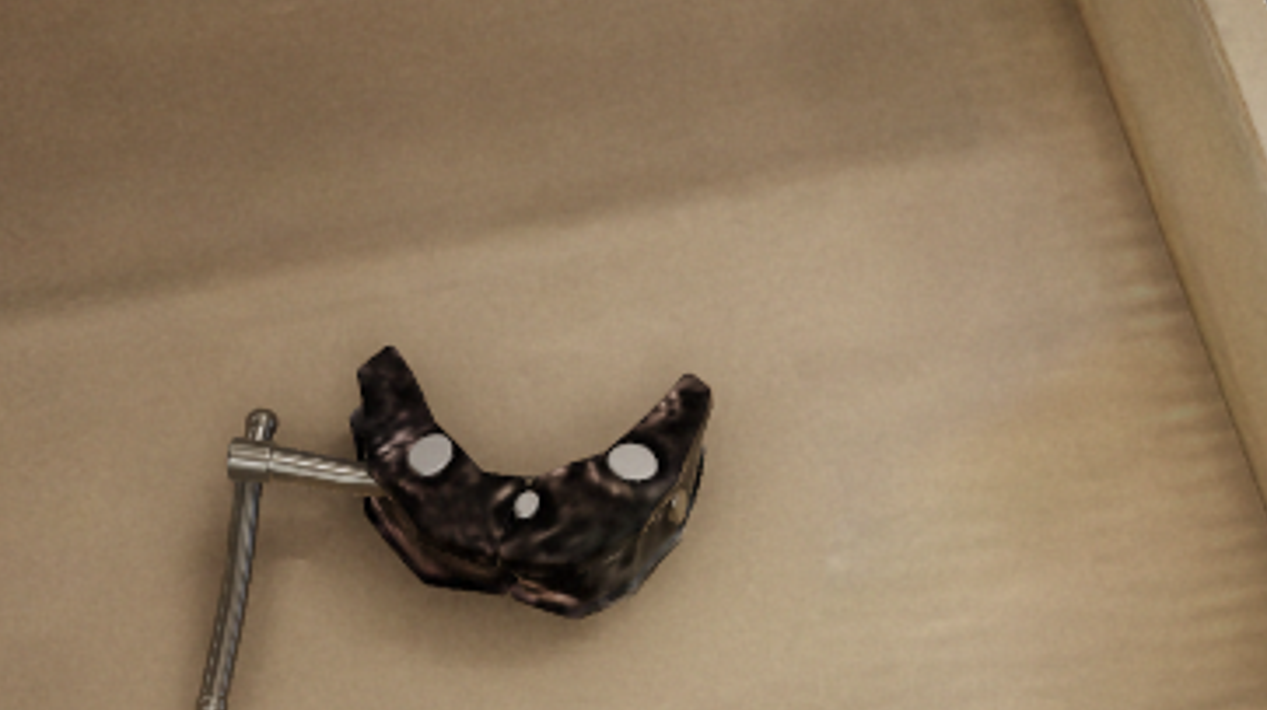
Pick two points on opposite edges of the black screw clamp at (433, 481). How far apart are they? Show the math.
Physical span ≈ 5.2 cm
Endpoints: (394, 346), (464, 590)
Span in the image = √((464 - 394)² + (590 - 346)²) = 254 px
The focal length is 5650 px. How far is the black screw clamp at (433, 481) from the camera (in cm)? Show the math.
Distance from the camera = focal length · physical span / span in the image = 5650 · 5.2 / 254 = 115.7 cm
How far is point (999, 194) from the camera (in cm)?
120.7
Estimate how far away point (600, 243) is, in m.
1.190
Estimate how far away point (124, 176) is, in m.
1.186
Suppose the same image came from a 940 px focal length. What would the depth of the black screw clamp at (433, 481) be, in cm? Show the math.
Distance from the camera = focal length · physical span / span in the image = 940 · 5.2 / 254 = 19.2 cm
